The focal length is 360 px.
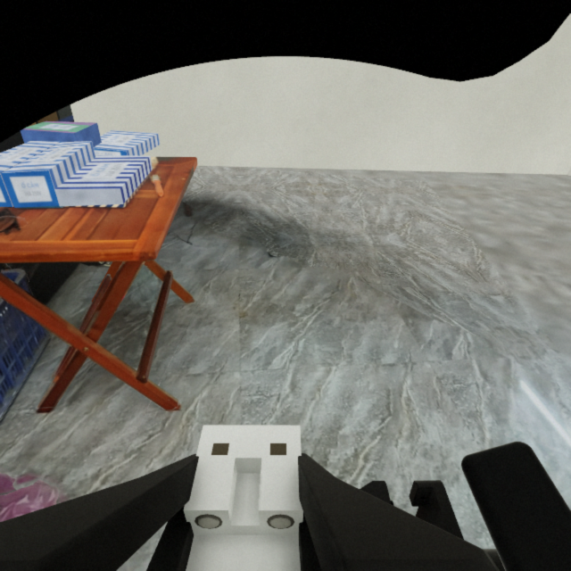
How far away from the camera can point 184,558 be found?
9.4cm

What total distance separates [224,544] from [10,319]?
117.5 cm

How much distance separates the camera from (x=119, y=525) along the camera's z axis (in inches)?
2.40

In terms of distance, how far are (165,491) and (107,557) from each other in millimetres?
24

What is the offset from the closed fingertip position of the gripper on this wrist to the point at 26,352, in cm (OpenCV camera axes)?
(-76.4, 14.1, 96.5)

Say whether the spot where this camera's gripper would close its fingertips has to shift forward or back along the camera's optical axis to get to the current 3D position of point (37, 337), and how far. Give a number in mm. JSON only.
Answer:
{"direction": "forward", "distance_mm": 1031}

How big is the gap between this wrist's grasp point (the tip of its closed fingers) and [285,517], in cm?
2.2

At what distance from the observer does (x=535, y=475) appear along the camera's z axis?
109 millimetres

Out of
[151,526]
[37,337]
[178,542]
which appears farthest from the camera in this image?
[37,337]

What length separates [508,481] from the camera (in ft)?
0.36

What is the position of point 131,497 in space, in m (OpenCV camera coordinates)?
(-0.029, 0.040, 0.068)

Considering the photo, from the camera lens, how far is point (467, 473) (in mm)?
119

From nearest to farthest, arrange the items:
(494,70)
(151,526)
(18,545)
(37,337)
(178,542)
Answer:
(494,70) < (18,545) < (151,526) < (178,542) < (37,337)

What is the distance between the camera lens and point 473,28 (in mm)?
15

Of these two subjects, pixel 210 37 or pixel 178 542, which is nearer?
pixel 210 37

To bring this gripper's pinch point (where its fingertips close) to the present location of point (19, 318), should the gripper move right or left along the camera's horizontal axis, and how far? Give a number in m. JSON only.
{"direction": "left", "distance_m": 0.761}

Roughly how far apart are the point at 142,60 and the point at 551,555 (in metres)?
0.14

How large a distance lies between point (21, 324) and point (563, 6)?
131.5cm

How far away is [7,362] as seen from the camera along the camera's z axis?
99.0cm

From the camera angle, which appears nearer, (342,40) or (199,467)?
(342,40)

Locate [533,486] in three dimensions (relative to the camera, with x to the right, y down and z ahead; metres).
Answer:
(0.074, 0.060, 0.107)

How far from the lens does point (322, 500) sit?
66 mm

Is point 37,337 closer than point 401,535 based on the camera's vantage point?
No

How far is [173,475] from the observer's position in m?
0.09

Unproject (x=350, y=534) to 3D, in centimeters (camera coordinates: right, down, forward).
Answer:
(0.9, 3.5, 5.0)
